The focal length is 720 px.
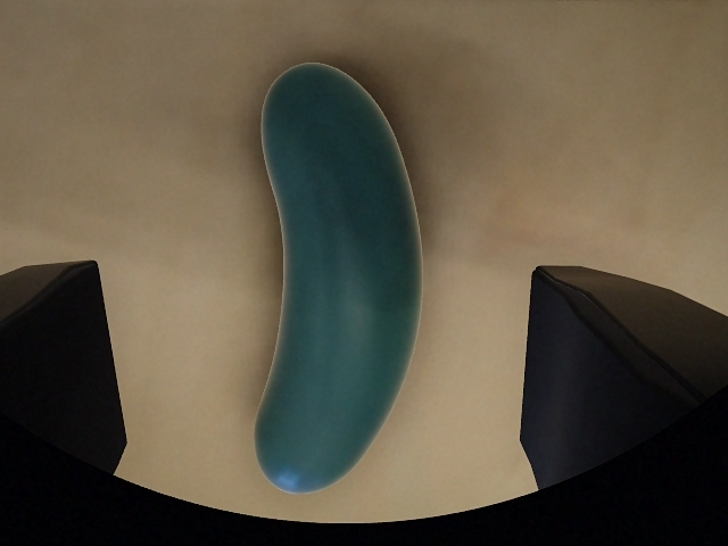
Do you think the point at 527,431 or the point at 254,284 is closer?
the point at 527,431

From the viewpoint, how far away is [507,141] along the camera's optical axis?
12.2 centimetres

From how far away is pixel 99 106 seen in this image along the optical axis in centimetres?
12.1

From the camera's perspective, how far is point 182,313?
133mm

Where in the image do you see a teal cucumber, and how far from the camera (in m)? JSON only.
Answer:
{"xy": [325, 352], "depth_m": 0.107}

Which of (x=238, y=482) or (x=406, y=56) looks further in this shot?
(x=238, y=482)

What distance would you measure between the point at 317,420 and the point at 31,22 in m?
0.079

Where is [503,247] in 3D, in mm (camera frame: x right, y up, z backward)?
(25, 5, -128)

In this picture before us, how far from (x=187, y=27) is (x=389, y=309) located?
56mm

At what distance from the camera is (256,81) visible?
0.119m

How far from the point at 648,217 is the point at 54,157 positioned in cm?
10.3

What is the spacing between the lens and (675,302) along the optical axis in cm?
6.5

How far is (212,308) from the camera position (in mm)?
132

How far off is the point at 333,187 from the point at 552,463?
1.87 inches

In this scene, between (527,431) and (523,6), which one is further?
(523,6)

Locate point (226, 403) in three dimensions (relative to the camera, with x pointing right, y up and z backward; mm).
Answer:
(-26, -25, -139)

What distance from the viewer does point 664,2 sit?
4.50 inches

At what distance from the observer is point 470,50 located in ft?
0.384
